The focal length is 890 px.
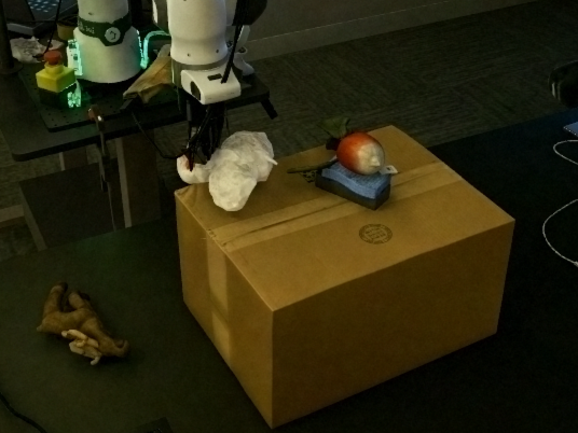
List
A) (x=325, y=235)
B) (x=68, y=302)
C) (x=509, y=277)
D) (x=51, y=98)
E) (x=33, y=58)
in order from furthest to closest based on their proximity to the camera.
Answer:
(x=33, y=58)
(x=51, y=98)
(x=509, y=277)
(x=68, y=302)
(x=325, y=235)

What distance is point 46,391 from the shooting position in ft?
4.932

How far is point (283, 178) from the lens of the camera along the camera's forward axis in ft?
5.142

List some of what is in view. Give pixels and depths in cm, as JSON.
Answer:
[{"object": "radish plush", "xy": [368, 157], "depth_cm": 143.7}, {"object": "stop switch", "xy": [58, 74], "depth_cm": 190.5}, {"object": "black cable", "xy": [1, 396], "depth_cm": 146.3}, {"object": "brown plush animal", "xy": [83, 325], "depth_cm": 156.2}]

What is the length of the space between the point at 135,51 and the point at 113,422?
2.940 ft

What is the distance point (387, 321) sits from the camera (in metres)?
1.442

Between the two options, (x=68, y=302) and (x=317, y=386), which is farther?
(x=68, y=302)

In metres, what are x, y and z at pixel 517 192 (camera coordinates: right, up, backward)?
(0.512, 0.055, -1.998)

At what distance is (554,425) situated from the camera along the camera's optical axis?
1457mm

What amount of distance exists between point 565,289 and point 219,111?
79.0 cm

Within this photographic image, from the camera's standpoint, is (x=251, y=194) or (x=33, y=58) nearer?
(x=251, y=194)

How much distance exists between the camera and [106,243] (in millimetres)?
1832

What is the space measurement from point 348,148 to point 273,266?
240 mm

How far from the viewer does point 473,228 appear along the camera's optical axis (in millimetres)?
1449

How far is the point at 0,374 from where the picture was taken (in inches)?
60.39

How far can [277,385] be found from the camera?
54.52 inches

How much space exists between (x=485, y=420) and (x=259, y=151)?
577mm

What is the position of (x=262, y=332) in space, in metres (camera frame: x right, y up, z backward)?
(-0.040, -0.175, -1.345)
